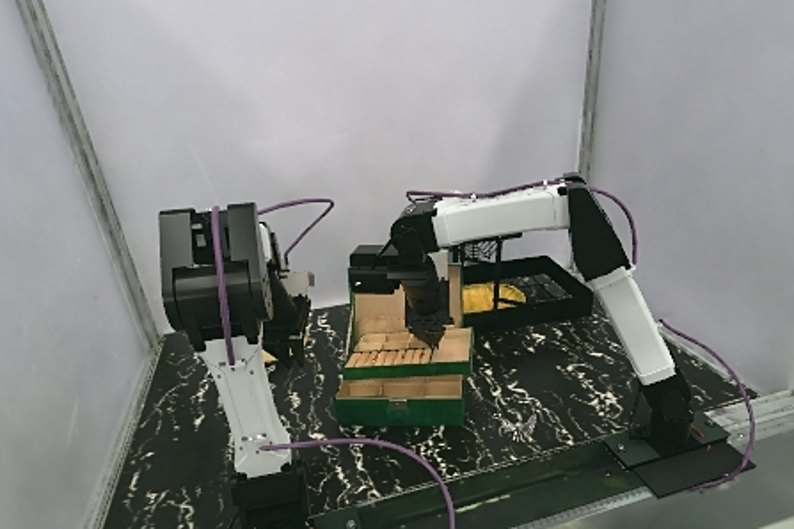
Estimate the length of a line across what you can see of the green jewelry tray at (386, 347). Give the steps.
Actual span ≈ 21.7 cm
Edges: (348, 358), (472, 350)
Span in the image = sqrt((472 - 348)^2 + (358 - 350)^2) = 124 px
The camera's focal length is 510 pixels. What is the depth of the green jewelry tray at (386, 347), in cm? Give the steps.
Depth = focal length * actual span / span in the image = 510 * 21.7 / 124 = 89.2 cm
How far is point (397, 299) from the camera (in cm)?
103.1
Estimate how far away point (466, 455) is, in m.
0.839
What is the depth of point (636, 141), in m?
1.225
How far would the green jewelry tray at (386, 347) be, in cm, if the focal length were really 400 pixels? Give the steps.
Depth = focal length * actual span / span in the image = 400 * 21.7 / 124 = 70.0 cm
